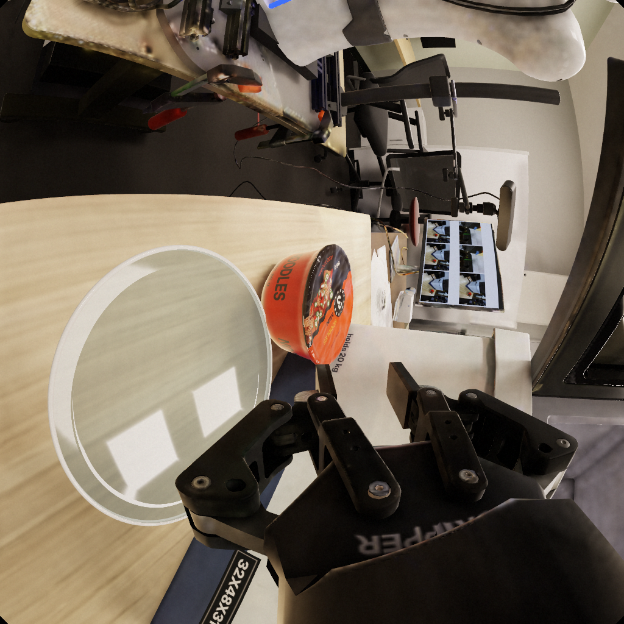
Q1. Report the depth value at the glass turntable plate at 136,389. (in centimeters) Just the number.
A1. 18.5

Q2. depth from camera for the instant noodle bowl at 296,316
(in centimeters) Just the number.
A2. 29.3

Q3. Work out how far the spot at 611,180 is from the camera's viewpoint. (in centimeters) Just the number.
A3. 10.4

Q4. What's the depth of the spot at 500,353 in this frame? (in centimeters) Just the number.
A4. 30.6

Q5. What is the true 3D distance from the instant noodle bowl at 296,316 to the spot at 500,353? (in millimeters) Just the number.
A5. 243

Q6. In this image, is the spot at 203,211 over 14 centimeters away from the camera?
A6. Yes

